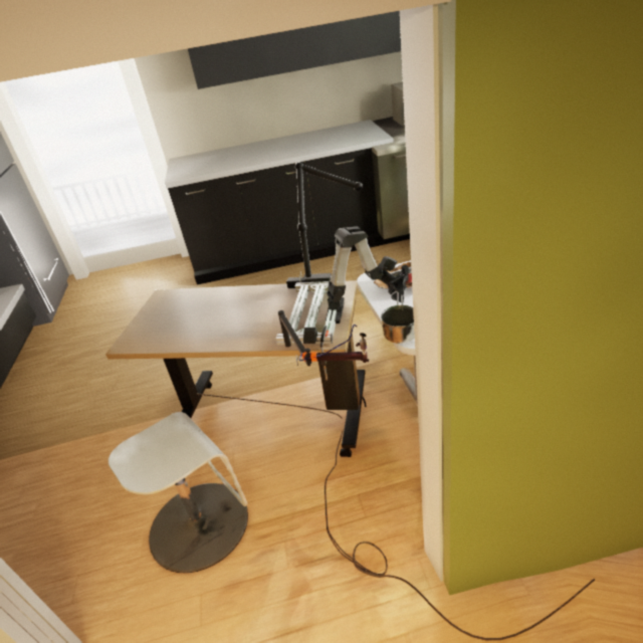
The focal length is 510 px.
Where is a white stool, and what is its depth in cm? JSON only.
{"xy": [210, 512], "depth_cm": 250.2}
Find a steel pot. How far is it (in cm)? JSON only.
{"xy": [398, 332], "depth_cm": 226.2}
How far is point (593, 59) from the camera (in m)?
1.001
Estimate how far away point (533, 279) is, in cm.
126.9
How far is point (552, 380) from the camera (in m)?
1.482
